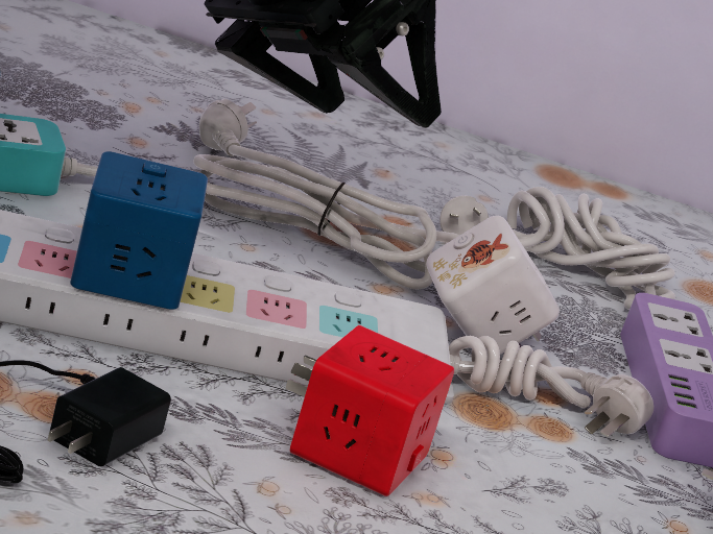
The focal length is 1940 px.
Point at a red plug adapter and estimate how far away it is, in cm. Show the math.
Position in the image: (394, 411)
Edges: (332, 472), (391, 339)
Size in the image = sqrt((391 - 332)^2 + (472 - 339)^2) = 145 px
True size: about 7.9 cm
Distance from the camera = focal length * true size / size in the image = 1940 * 7.9 / 145 = 105.7 cm
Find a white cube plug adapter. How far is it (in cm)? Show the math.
Position in the image: (483, 291)
Edges: (458, 236), (525, 339)
Size in the image = sqrt((525 - 458)^2 + (339 - 236)^2) = 123 px
True size: about 7.6 cm
Distance from the camera = focal length * true size / size in the image = 1940 * 7.6 / 123 = 119.9 cm
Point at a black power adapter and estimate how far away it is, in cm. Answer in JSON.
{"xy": [98, 404], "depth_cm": 96.1}
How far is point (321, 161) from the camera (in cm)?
138.6
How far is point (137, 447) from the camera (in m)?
0.986
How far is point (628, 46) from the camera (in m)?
1.487
